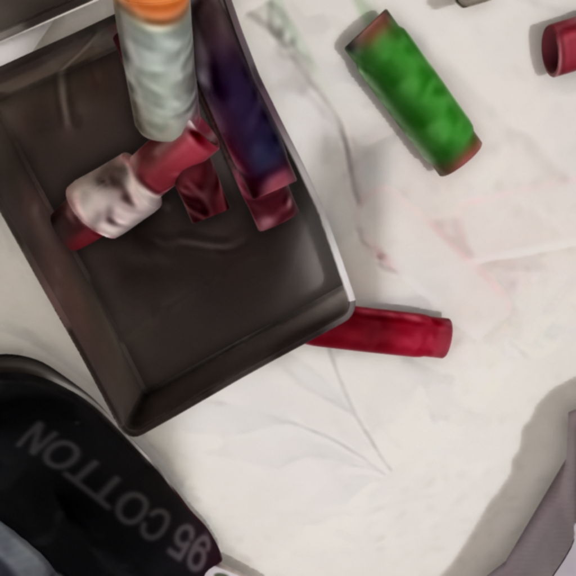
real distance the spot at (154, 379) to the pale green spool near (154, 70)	92mm
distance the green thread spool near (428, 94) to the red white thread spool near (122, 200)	91mm
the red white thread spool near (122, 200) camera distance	179mm
